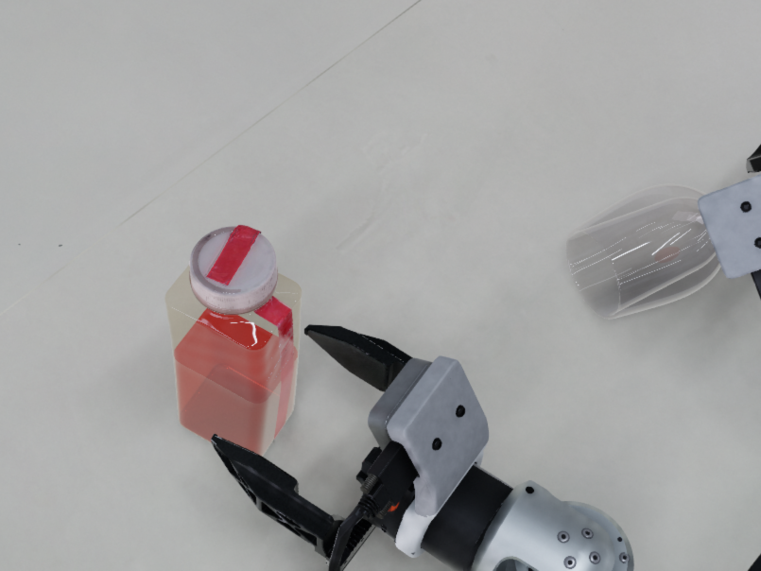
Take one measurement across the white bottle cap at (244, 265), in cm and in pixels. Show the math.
Physical size: about 3.9 cm
Opposite edges: (190, 273), (276, 262)
Size in pixels = sqrt((276 - 190)^2 + (273 - 262)^2) = 87 px
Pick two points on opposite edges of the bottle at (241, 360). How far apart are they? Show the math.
Physical size: about 6.2 cm
Opposite edges: (173, 358), (298, 362)
Size in pixels = sqrt((298 - 173)^2 + (362 - 358)^2) = 125 px
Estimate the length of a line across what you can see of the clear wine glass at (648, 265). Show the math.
Physical size: about 6.6 cm
Opposite edges: (625, 196), (662, 305)
Size in pixels = sqrt((662 - 625)^2 + (305 - 196)^2) = 115 px
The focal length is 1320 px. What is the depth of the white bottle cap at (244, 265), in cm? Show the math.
Distance from the camera = focal length * physical size / size in pixels = 1320 * 3.9 / 87 = 59.2 cm
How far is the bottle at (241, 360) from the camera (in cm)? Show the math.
Distance from the camera = focal length * physical size / size in pixels = 1320 * 6.2 / 125 = 65.5 cm
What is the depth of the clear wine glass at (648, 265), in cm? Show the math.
Distance from the camera = focal length * physical size / size in pixels = 1320 * 6.6 / 115 = 75.8 cm
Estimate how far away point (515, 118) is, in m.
0.87
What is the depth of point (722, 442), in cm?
76.0
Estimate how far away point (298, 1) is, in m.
0.90
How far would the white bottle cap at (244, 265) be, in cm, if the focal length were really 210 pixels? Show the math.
Distance from the camera = focal length * physical size / size in pixels = 210 * 3.9 / 87 = 9.4 cm
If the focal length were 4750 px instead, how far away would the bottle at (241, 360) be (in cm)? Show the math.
Distance from the camera = focal length * physical size / size in pixels = 4750 * 6.2 / 125 = 235.6 cm
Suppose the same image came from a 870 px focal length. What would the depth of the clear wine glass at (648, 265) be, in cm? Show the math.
Distance from the camera = focal length * physical size / size in pixels = 870 * 6.6 / 115 = 49.9 cm
